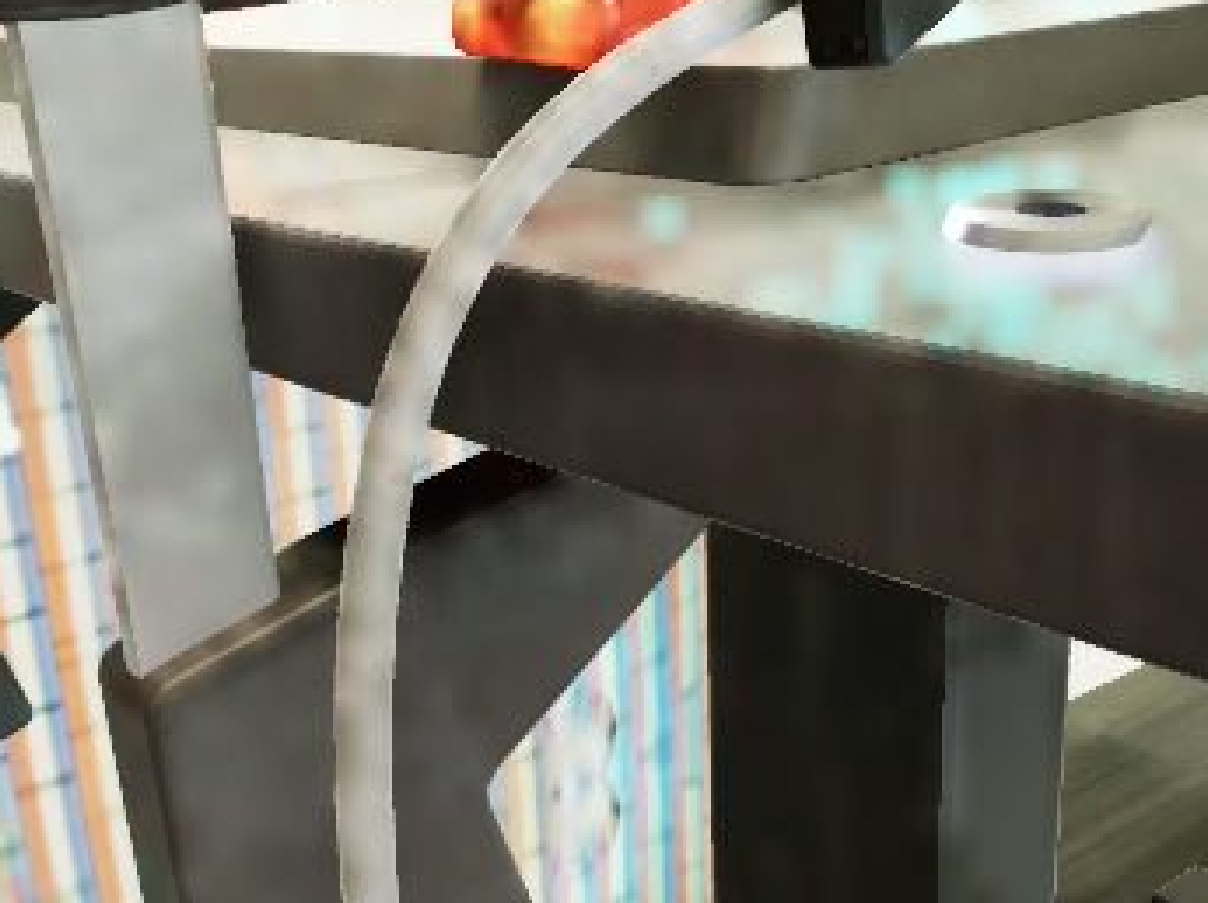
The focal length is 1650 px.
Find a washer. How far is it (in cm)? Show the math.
Pixel: (1094, 225)
Edge pixels: (946, 222), (1151, 222)
Apparent size = 1151 - 946 = 205 px
True size ~ 1.7 cm
Depth = focal length * true size / apparent size = 1650 * 1.7 / 205 = 13.7 cm
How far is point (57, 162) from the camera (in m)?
0.171
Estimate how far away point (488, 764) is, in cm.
21.9
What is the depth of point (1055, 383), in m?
0.106
